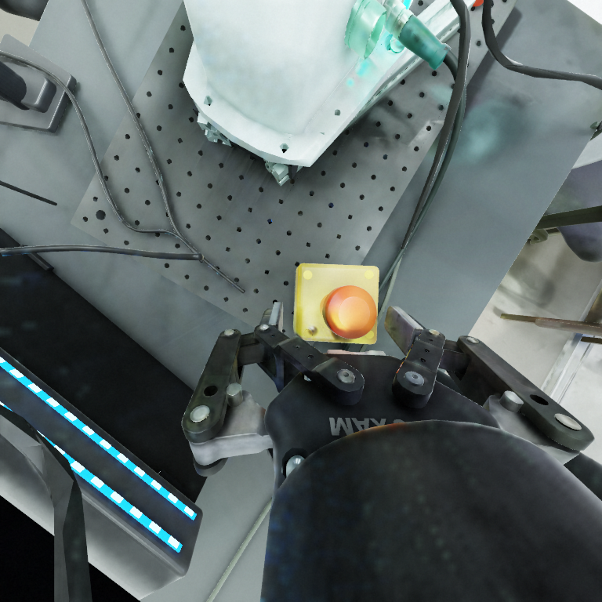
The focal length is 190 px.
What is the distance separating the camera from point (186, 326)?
0.233 metres

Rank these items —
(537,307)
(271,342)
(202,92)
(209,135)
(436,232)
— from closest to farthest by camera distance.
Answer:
(271,342) < (202,92) < (209,135) < (436,232) < (537,307)

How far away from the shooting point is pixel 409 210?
0.227 m

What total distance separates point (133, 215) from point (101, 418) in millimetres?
202

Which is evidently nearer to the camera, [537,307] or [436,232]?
[436,232]

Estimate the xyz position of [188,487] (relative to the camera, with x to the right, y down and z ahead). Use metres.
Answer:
(-0.092, 0.152, 0.157)

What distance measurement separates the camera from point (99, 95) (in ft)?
0.704

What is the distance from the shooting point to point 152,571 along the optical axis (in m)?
0.115

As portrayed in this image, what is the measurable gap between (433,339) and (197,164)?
27.6 centimetres

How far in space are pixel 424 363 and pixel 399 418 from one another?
0.029 meters

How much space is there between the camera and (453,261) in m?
0.232

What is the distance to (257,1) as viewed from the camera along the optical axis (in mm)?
111

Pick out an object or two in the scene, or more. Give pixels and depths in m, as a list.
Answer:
- stop button (333, 303): 0.136 m
- cord (8, 56): 0.191 m

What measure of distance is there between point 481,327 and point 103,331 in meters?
1.545

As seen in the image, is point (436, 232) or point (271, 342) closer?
point (271, 342)

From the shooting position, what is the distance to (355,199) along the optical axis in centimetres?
21.7

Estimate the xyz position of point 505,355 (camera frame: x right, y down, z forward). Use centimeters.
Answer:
(119.2, 31.7, 111.5)

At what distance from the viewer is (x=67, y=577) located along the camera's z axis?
4.2 centimetres
